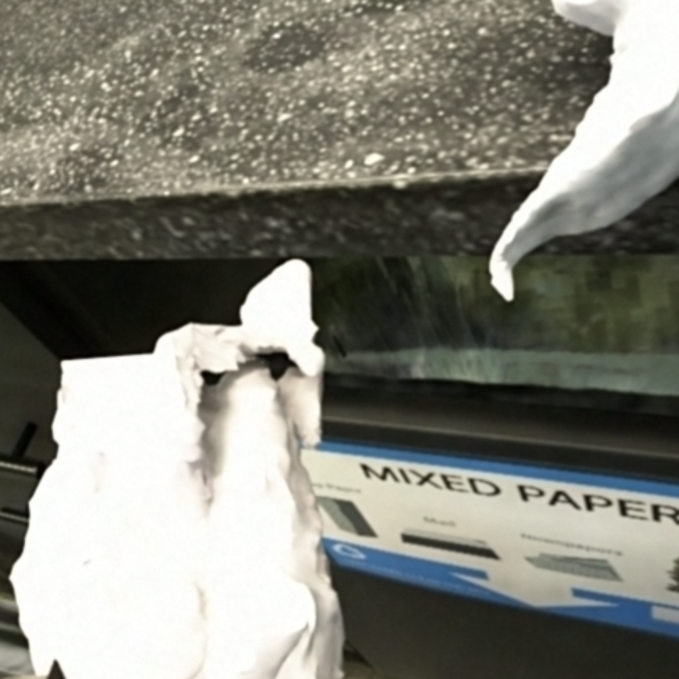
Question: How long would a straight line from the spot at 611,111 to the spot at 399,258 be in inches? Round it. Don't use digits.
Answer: Twenty-two inches

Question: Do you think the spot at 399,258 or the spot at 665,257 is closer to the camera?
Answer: The spot at 399,258

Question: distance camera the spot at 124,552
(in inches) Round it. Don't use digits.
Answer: Six inches

